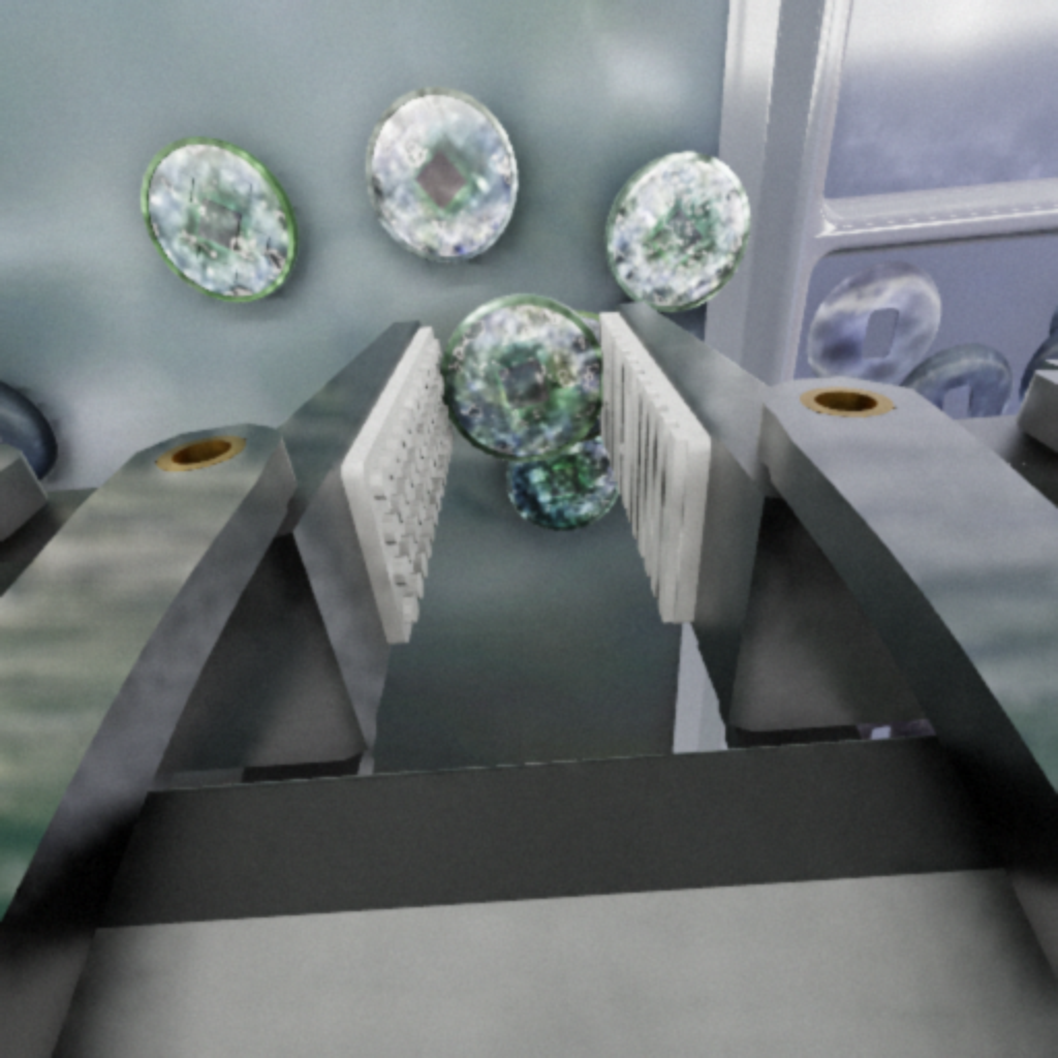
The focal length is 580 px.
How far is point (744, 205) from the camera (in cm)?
11.2
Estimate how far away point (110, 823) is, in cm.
2.0
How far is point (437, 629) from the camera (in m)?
0.174
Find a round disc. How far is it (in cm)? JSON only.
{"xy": [916, 329], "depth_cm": 12.4}
